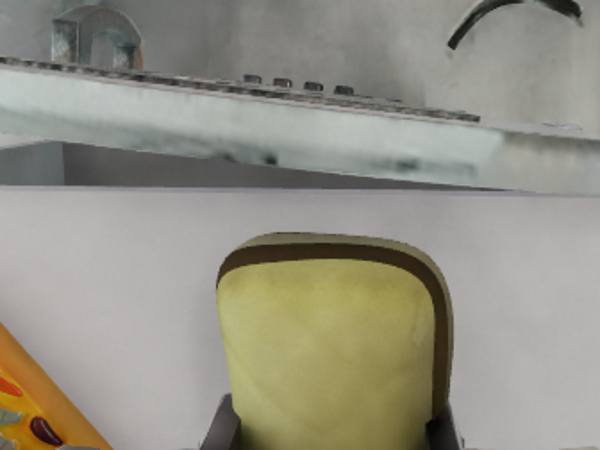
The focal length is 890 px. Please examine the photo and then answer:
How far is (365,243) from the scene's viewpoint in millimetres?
189

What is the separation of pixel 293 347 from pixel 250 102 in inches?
1.97

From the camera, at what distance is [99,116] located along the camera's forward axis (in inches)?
7.26

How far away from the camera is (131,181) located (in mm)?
486

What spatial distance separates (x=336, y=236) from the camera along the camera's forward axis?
0.647 feet

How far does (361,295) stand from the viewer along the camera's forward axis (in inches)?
6.87

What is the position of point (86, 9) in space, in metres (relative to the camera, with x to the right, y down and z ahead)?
(-0.097, -0.098, 0.422)

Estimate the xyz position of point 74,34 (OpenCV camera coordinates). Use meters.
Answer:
(-0.097, -0.082, 0.400)

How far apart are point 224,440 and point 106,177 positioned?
33.3 centimetres

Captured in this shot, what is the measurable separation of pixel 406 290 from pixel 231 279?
0.04 metres

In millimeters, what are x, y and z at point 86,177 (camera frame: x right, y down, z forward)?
(-114, -25, 488)

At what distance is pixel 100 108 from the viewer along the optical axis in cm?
18.4

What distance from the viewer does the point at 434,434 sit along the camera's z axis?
17.3cm

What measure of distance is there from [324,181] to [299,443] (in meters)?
0.31

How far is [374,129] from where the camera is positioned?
7.28 inches

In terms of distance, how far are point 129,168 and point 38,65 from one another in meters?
0.25

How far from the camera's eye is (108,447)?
0.25 m

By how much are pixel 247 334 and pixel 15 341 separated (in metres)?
0.09
